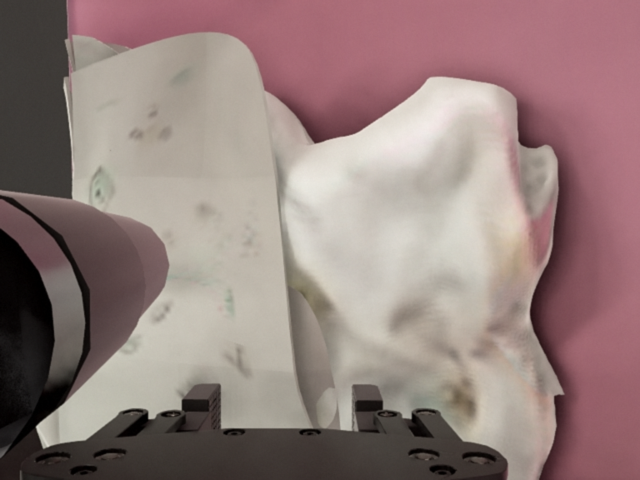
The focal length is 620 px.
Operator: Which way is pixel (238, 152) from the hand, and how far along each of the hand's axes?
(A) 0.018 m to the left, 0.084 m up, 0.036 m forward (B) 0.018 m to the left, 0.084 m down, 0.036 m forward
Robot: (A) 0.018 m to the left, 0.084 m up, 0.036 m forward
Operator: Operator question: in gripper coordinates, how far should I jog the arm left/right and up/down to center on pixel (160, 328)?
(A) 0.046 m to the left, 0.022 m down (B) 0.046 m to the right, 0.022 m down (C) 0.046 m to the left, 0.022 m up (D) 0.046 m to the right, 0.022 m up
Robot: (C) 0.046 m to the left, 0.022 m up
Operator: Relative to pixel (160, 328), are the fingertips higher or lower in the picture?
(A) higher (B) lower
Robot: (B) lower
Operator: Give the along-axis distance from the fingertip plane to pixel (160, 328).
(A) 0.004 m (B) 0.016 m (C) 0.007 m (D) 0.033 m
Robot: (D) 0.033 m
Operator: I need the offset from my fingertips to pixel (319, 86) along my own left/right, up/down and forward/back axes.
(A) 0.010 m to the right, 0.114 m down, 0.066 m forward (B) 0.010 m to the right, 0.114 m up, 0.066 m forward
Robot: (B) 0.010 m to the right, 0.114 m up, 0.066 m forward
